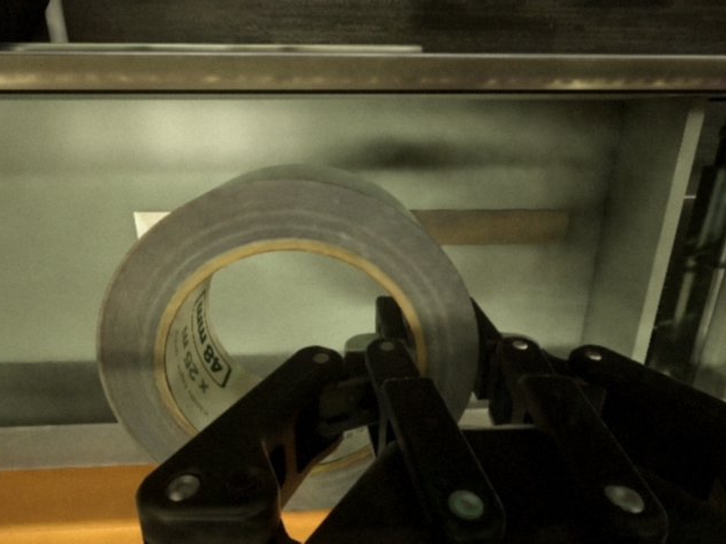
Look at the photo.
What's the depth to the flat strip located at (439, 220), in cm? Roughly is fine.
31 centimetres or so.
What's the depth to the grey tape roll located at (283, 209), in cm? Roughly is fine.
12 centimetres or so.
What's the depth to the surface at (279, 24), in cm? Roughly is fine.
97 centimetres or so.
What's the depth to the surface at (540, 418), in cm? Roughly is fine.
9 centimetres or so.
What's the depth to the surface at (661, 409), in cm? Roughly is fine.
10 centimetres or so.
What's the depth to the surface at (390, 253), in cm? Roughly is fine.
12 centimetres or so.
